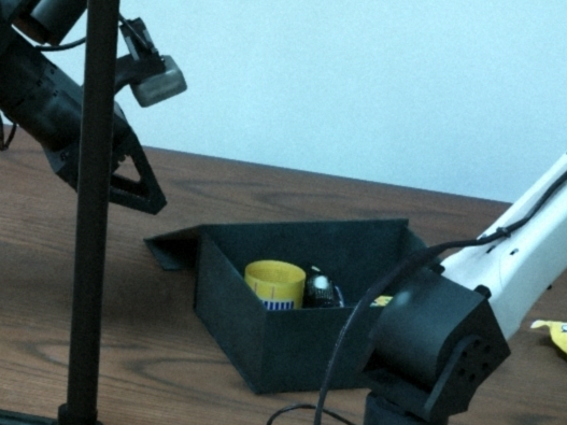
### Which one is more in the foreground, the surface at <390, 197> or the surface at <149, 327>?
surface at <149, 327>

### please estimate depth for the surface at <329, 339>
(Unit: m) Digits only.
1.90

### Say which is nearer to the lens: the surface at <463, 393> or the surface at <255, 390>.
surface at <463, 393>

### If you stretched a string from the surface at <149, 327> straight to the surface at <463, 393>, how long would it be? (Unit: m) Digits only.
0.44

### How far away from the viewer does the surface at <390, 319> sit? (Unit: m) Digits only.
1.67

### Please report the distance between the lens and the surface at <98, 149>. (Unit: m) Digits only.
1.63

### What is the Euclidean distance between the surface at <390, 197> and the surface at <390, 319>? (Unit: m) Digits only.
0.73

